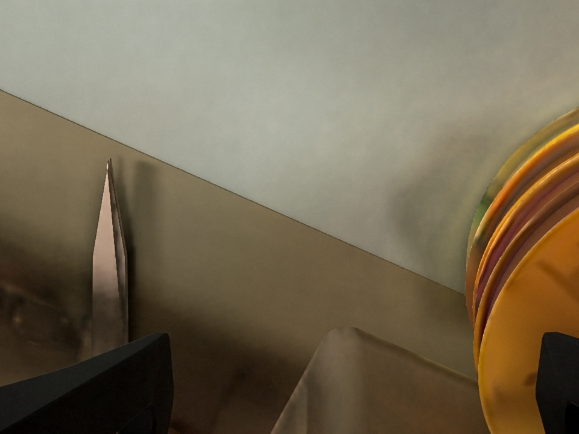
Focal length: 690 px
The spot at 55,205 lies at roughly 10.0 inches from the camera.
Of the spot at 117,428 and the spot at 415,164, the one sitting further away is the spot at 415,164.
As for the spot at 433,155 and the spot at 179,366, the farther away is the spot at 179,366.
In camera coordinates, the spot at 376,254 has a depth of 10.0 inches.
